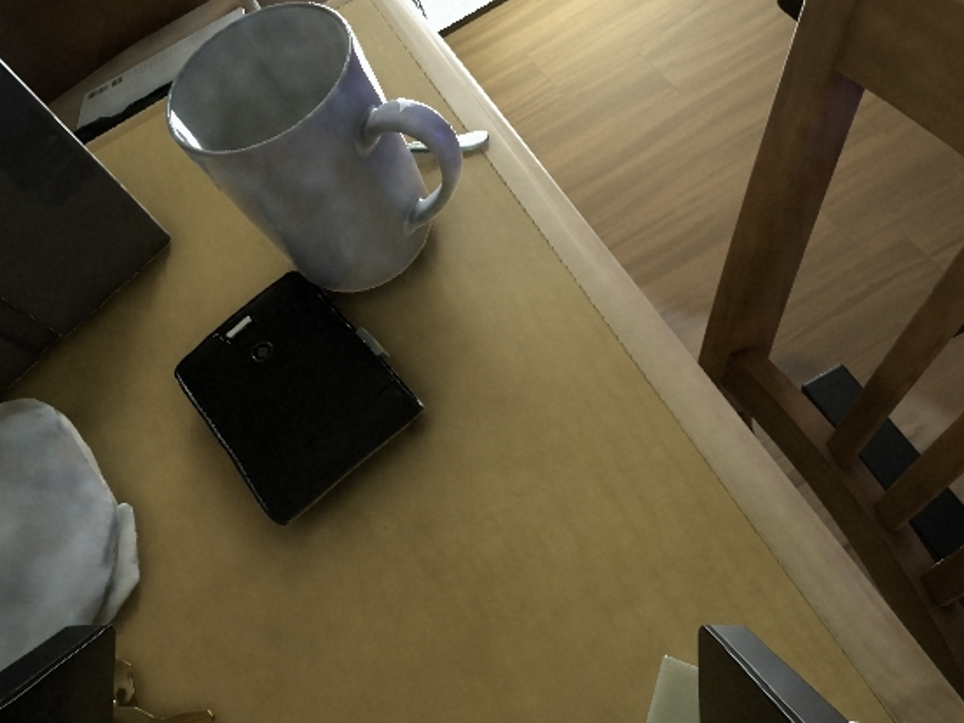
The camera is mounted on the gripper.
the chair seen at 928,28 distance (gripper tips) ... 30.1 centimeters.
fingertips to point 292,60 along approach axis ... 23.3 centimeters.
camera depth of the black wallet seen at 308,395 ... 35.9 centimeters.
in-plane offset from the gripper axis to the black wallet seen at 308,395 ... Left: 6.1 centimeters, up: 3.5 centimeters.
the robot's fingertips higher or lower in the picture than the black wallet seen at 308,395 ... Lower.
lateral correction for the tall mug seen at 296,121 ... Left.
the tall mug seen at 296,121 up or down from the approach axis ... Up.
